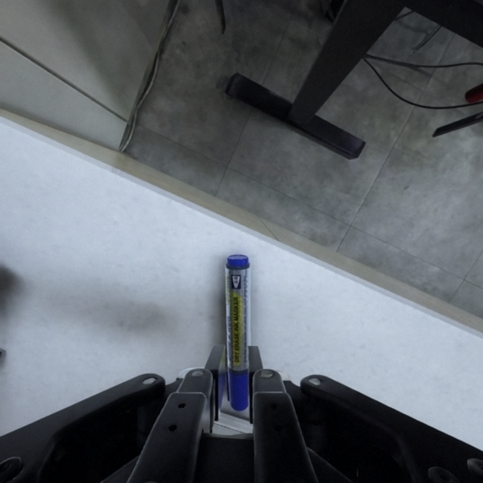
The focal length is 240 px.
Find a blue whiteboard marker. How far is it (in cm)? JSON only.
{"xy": [240, 270], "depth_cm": 17.0}
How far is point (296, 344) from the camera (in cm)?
20.1
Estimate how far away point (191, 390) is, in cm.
8.4
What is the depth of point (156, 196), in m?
0.179
